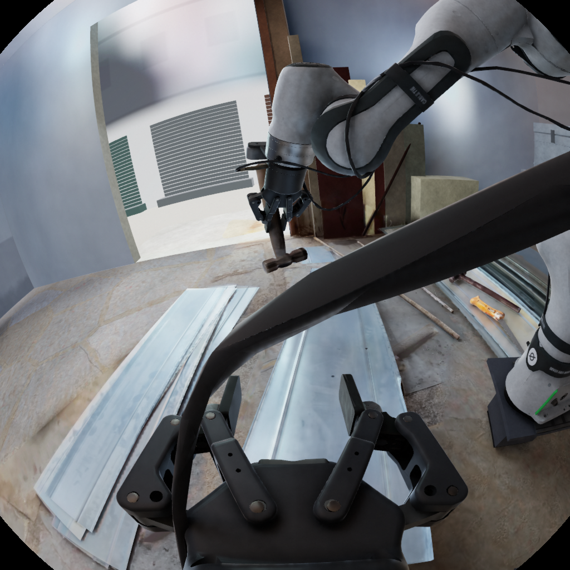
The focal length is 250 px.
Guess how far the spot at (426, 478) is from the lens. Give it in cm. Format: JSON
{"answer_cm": 7.0}
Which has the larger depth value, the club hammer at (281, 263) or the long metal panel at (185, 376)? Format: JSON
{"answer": "long metal panel"}
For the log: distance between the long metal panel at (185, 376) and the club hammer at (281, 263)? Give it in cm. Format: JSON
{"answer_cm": 54.6}
